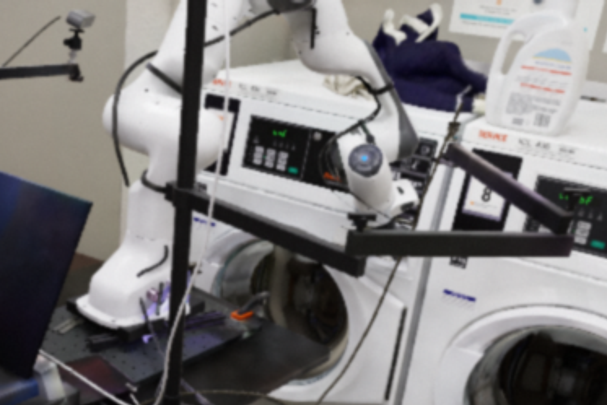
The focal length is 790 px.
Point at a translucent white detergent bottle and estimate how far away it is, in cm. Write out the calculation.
Position in the image: (528, 108)
Edge pixels: (494, 55), (585, 73)
Apparent size = √((585 - 494)² + (73 - 55)²) = 93 px
True size ≈ 18.5 cm
Depth = focal length · true size / apparent size = 790 · 18.5 / 93 = 157.2 cm
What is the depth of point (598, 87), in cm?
222.2
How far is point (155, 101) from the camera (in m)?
1.357
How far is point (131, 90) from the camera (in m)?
1.384
